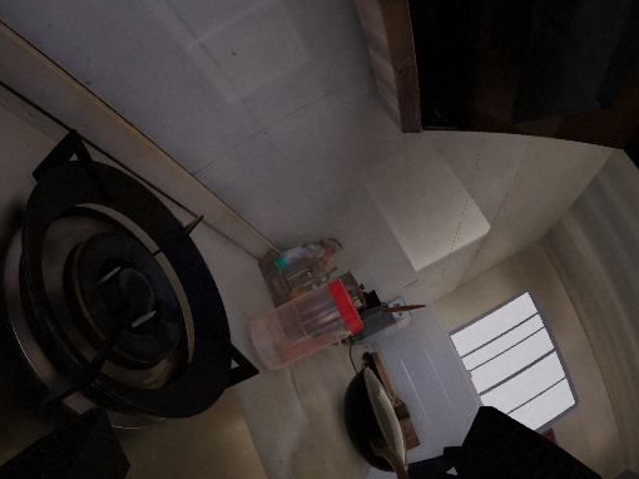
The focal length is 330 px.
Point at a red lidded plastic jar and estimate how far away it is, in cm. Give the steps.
Pixel: (306, 319)
Edges: (253, 350), (338, 308)
Size in the image = sqrt((338 - 253)**2 + (350 - 308)**2) = 95 px
Actual size ~ 15.6 cm
Distance from the camera = focal length * actual size / size in the image = 330 * 15.6 / 95 = 54.2 cm
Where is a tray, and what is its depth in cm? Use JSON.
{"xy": [267, 260], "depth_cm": 80.0}
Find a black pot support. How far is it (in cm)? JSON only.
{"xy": [197, 378], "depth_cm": 28.7}
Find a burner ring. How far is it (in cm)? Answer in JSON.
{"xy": [108, 251], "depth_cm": 26.1}
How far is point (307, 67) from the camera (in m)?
0.40
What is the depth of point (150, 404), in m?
0.21
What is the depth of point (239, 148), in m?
0.50
